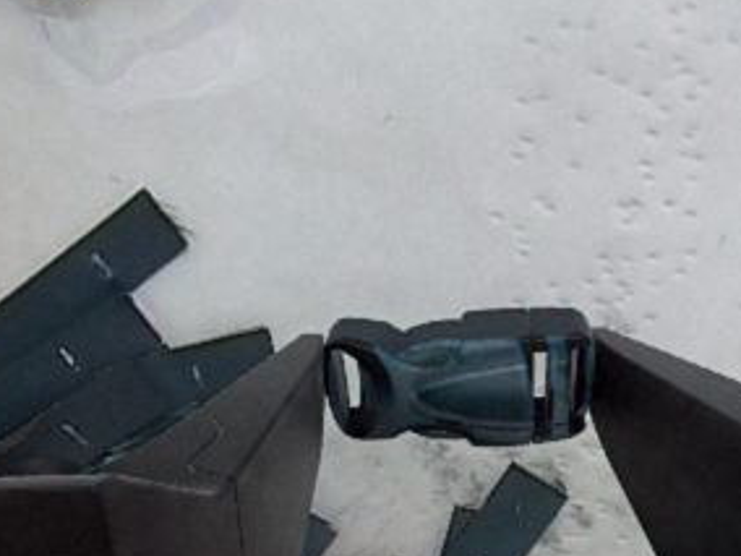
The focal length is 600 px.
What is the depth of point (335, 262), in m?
0.170
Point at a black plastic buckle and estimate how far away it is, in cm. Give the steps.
Position in the image: (397, 392)
Opposite edges: (324, 384), (594, 373)
Size in the image = sqrt((594 - 324)^2 + (384 - 373)^2) = 270 px
True size ≈ 4.6 cm
Depth = focal length * true size / size in the image = 600 * 4.6 / 270 = 10.2 cm
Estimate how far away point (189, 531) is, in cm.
4.9
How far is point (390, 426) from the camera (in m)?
0.105
